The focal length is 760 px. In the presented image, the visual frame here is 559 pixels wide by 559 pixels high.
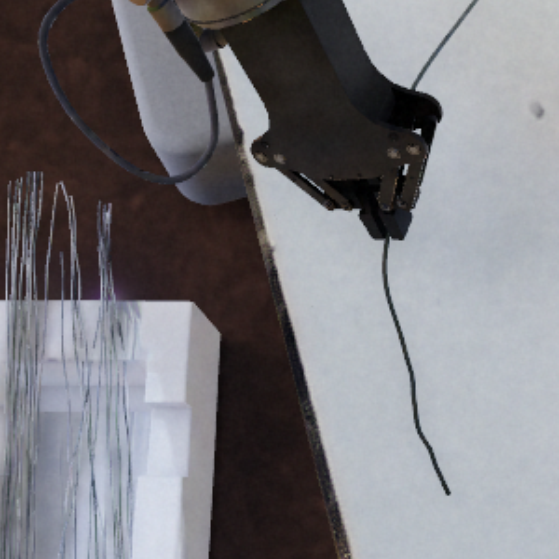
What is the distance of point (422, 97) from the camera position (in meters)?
0.327

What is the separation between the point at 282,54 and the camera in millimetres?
309

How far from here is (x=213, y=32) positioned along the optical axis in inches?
12.88

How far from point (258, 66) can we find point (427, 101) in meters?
0.072

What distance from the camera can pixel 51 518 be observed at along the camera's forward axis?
3.553 feet

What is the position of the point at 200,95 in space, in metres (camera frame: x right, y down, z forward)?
(-0.104, -0.244, 1.061)

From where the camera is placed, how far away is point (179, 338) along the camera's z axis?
1.024 metres

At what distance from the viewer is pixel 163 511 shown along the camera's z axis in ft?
3.138

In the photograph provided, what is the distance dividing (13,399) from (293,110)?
0.827 metres

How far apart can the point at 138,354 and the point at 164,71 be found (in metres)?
0.385

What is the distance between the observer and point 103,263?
104.9 cm

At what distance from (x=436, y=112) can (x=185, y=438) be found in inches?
30.37

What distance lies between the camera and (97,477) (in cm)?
108.9

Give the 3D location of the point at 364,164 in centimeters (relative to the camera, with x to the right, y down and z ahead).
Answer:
(3.8, -5.1, 34.2)

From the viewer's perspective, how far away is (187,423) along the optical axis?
1.026 meters

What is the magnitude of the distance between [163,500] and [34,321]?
0.304m

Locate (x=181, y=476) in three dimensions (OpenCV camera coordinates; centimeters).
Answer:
(-12.8, 25.9, 100.2)
